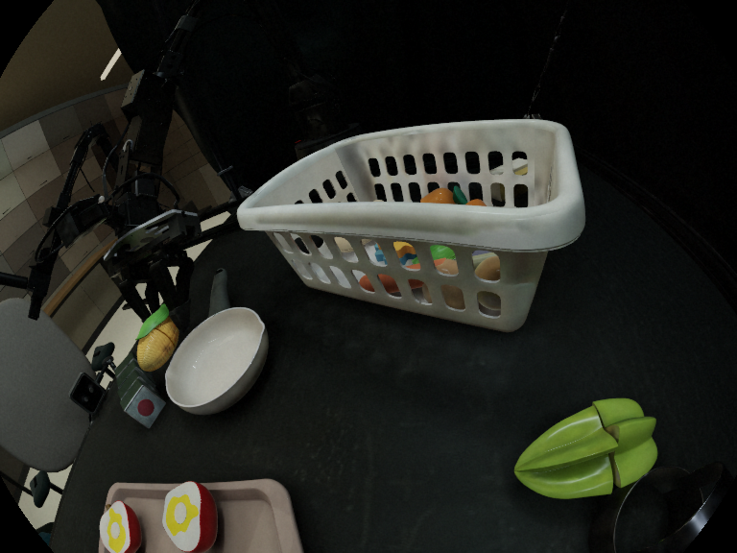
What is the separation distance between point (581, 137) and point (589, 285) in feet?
1.14

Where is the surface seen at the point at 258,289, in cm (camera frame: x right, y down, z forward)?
(-13.7, 1.6, 34.3)

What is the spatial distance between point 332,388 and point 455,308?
0.353ft

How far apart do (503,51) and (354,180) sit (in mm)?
471

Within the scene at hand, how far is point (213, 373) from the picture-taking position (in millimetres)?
245

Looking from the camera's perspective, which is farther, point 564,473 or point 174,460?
point 174,460

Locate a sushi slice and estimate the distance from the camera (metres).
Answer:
(142, 409), 0.203 metres

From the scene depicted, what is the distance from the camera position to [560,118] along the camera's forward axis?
404 millimetres

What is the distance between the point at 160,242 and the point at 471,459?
0.32 m

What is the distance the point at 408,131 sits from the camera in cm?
28.8

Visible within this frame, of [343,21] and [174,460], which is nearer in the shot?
[174,460]

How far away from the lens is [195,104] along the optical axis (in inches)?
20.59

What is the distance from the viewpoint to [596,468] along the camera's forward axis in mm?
81

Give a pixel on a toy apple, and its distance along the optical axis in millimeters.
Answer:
(190,514), 114 millimeters

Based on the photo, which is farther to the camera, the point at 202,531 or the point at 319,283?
the point at 319,283

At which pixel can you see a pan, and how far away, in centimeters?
(233, 360), 25.2 centimeters

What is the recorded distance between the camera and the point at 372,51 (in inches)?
19.47

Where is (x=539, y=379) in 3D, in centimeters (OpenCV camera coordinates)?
(11.1, 6.7, 15.6)

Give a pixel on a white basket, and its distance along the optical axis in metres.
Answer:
(496,228), 0.110 metres

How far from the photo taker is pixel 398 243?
27.7 centimetres

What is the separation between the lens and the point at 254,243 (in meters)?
0.46
